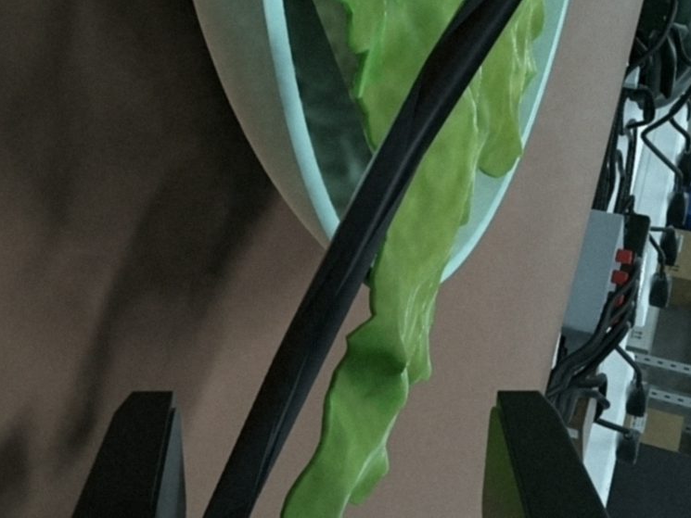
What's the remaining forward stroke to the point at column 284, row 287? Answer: 6.6 cm
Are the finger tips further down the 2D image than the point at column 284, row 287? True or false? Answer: true
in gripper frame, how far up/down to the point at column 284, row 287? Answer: 1.6 cm down
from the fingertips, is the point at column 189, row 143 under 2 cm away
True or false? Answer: false
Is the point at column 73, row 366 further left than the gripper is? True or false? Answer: true
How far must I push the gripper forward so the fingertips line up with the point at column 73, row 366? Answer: 0.7 cm
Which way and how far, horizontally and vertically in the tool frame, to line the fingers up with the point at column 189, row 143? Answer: 2.2 cm to the left / 2.9 cm up
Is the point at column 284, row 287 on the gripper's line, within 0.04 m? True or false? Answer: true
